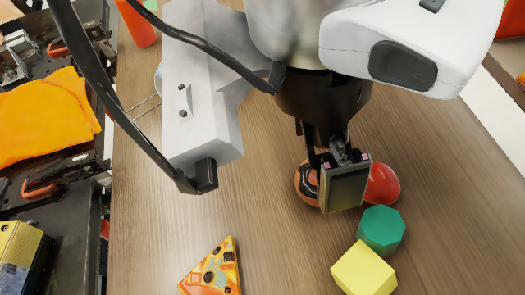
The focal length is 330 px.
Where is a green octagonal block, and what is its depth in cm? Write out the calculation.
Location: (383, 229)
Edges: (360, 222), (401, 238)
Apparent size = sqrt((401 - 360)^2 + (238 - 222)^2) = 44 px
True size ≈ 3.7 cm
Distance = focal length * true size / apparent size = 330 * 3.7 / 44 = 27.8 cm
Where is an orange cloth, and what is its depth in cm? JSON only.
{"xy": [29, 126], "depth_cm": 44.2}
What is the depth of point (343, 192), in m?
0.23
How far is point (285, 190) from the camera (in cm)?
37.7
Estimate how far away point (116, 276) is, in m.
0.35
